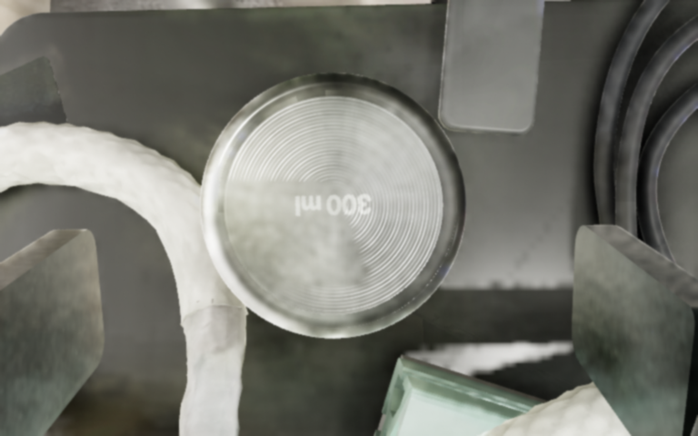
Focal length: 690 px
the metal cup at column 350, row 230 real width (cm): 5
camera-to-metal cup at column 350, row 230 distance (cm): 15
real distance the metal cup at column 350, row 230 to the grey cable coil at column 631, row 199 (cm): 10
